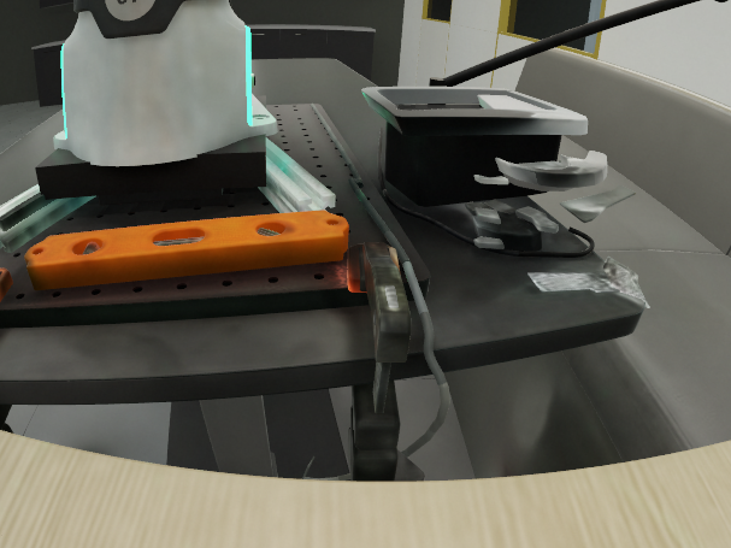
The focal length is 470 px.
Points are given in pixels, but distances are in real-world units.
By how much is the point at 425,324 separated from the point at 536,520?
118 mm

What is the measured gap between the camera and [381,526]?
0.432 ft

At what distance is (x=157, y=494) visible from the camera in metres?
0.132

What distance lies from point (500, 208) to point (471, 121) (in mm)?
66

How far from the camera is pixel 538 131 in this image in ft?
1.128

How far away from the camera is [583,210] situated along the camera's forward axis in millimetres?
344

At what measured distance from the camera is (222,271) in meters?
0.252

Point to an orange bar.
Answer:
(107, 261)

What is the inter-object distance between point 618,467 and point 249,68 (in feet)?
1.067

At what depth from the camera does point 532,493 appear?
143 millimetres

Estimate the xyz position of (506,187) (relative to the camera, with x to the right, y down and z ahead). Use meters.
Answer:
(0.125, -0.076, 0.396)

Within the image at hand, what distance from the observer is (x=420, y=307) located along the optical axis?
240 millimetres

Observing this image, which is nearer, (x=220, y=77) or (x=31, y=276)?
(x=31, y=276)

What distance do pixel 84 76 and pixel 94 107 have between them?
0.025 metres

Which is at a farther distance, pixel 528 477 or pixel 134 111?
pixel 134 111

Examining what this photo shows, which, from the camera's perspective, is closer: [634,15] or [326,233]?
[326,233]

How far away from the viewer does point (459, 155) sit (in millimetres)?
358

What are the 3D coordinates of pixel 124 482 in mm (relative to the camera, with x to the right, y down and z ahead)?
(-81, 71, 133)
